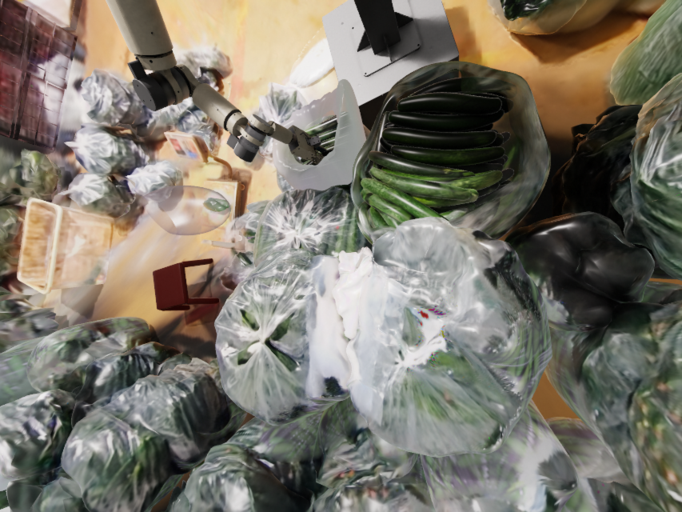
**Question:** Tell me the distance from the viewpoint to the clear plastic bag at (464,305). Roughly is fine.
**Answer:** 0.54m

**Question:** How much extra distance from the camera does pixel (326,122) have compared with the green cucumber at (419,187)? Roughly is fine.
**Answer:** 0.47m

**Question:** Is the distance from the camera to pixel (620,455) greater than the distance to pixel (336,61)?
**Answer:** no

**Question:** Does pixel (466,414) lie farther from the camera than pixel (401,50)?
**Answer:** no

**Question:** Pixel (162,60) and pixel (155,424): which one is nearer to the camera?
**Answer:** pixel (162,60)

